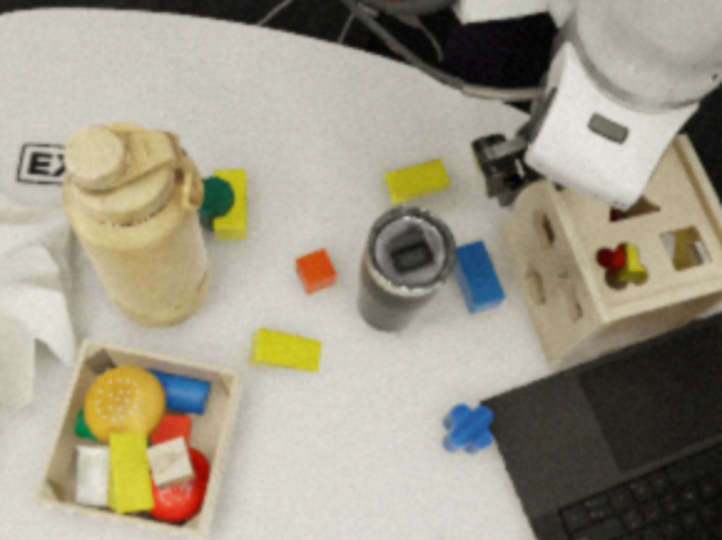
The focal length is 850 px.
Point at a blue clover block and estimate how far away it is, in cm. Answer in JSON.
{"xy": [466, 436], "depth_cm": 71.7}
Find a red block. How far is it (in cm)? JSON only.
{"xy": [324, 274], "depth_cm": 77.3}
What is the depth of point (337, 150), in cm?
85.9
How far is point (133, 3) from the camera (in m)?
1.728
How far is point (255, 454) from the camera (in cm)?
73.5
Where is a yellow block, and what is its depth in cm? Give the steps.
Position in the image: (421, 177)
Endpoints: (388, 189), (445, 173)
Apparent span = √((445 - 388)² + (189 - 173)²) = 59 px
Actual span ≈ 6.0 cm
Depth = focal length · actual span / apparent span = 850 · 6.0 / 59 = 86.4 cm
